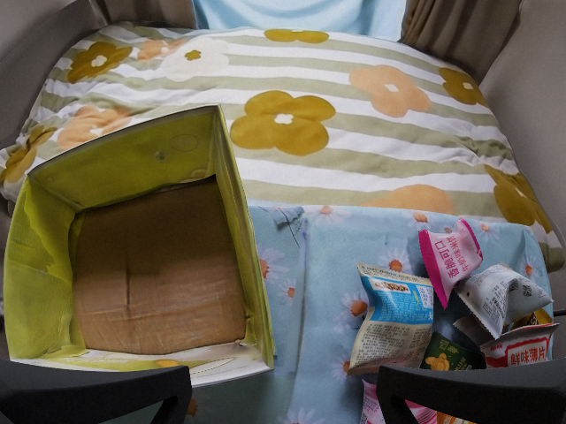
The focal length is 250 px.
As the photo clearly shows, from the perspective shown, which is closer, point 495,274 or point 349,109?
point 495,274

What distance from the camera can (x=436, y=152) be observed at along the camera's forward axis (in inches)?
24.79

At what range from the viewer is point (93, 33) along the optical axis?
2.550 ft

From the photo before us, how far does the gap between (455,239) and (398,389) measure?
0.282 meters

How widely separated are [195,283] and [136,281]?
0.089 meters

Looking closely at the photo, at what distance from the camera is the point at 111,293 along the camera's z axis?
0.884ft

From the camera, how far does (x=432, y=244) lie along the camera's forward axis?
0.281 meters

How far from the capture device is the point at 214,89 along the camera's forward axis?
73.8 cm

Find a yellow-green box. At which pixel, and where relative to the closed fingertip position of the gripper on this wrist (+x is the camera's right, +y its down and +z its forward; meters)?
[108, 244], offset (-0.256, -0.019, 0.223)

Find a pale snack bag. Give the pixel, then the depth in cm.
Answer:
(500,290), 19.6 cm

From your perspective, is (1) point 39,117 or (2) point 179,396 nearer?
(2) point 179,396

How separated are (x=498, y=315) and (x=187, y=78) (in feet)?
3.324

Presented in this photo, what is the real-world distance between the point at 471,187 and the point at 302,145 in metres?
0.464

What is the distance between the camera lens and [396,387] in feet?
0.205

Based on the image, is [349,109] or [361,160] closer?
[361,160]

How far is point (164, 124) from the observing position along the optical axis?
244 millimetres

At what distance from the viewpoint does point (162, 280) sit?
28.0cm

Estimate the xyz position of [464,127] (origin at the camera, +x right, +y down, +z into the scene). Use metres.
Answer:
(0.620, -0.288, 0.662)

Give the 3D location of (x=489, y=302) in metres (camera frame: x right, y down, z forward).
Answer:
(0.233, 0.102, 0.201)
